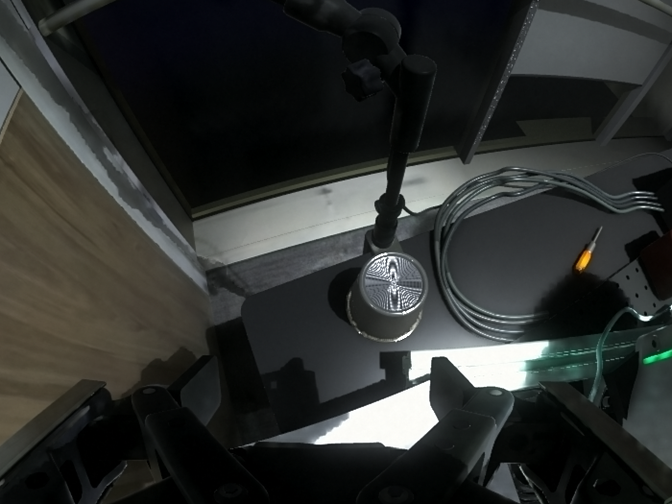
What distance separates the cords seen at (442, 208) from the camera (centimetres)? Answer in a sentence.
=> The cords seen at (442, 208) lie at roughly 35.5 centimeters from the camera.
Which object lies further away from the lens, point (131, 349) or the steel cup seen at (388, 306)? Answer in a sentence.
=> Seen from the camera, of point (131, 349) and the steel cup seen at (388, 306) the further one is point (131, 349).
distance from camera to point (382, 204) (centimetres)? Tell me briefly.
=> Point (382, 204) lies at roughly 28.4 centimeters from the camera.
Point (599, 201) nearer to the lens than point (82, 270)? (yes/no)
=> yes
